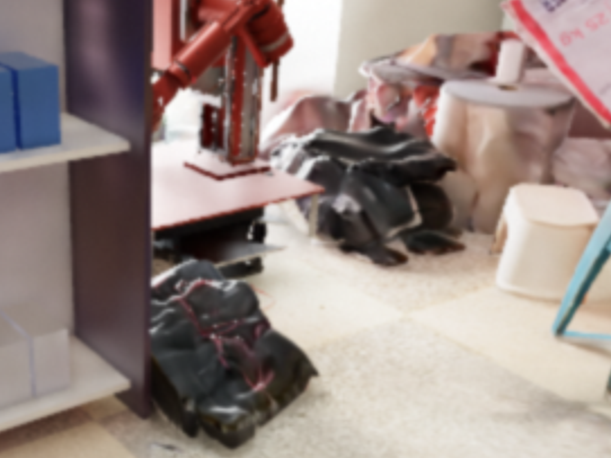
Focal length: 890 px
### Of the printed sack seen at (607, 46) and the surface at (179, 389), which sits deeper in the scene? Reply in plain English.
The printed sack seen at (607, 46) sits farther back.

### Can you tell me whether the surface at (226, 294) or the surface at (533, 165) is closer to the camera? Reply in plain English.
Going with the surface at (226, 294).

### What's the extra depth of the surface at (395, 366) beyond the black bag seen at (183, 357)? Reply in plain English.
Roughly 0.28 meters farther from the camera.

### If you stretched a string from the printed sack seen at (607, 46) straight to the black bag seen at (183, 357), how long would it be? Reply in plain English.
That's roughly 1.64 meters.

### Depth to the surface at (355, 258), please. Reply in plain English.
I'd say 2.63 meters.

